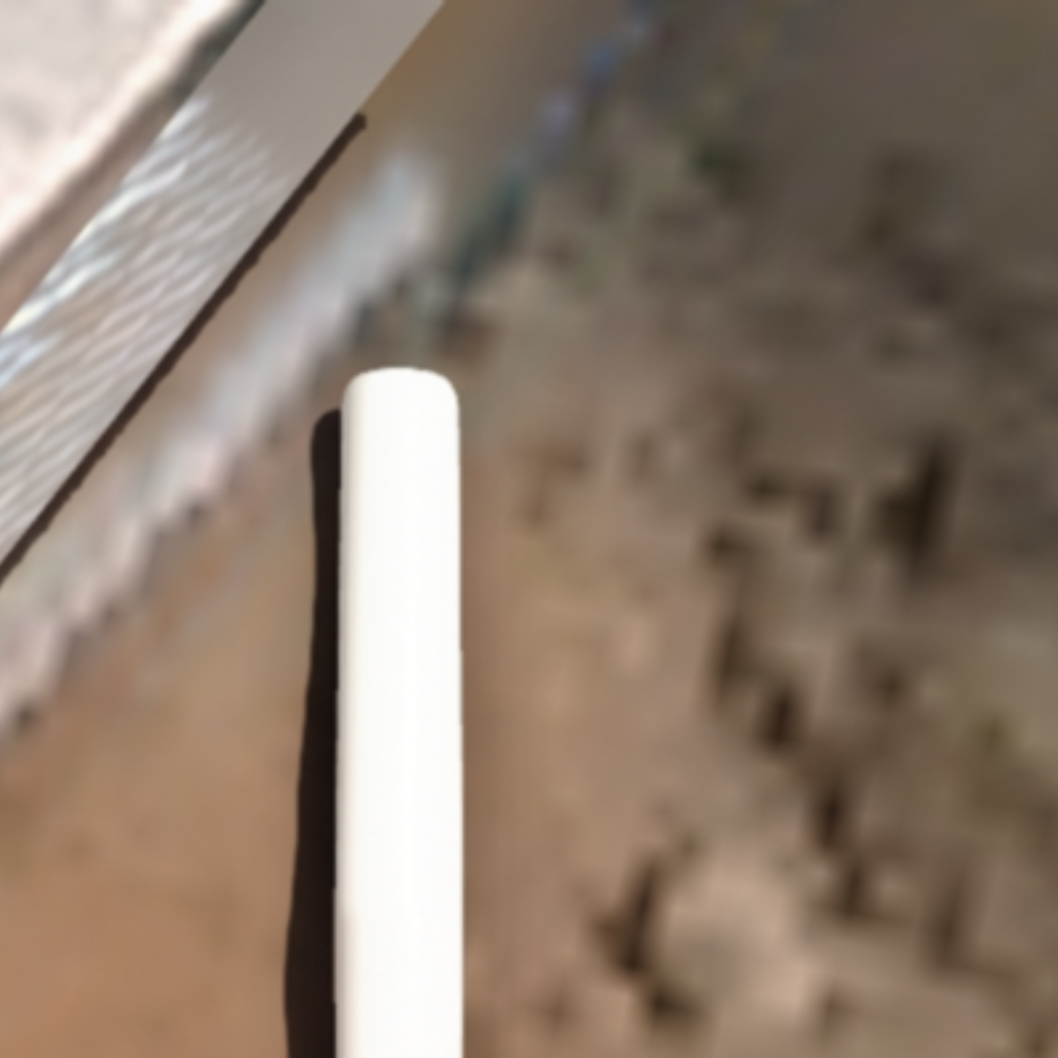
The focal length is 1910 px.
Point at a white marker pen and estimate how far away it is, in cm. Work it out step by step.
Position in the image: (390, 837)
Edges: (338, 712), (459, 712)
Size in pixels = 459 - 338 = 121 px
Real size ~ 1.1 cm
Depth = focal length * real size / size in pixels = 1910 * 1.1 / 121 = 17.4 cm
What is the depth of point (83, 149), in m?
0.123
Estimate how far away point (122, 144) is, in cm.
12.3
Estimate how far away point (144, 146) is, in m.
0.123
